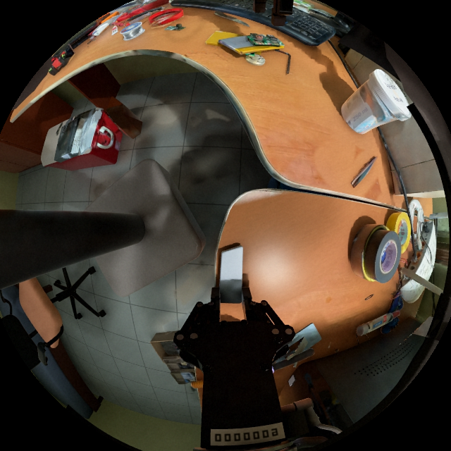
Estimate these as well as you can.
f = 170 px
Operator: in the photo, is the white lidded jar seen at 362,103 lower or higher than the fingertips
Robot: higher
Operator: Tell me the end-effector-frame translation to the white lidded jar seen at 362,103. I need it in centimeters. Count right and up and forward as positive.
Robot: (18.0, 23.8, 2.4)
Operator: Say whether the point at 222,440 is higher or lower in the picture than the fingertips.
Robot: lower
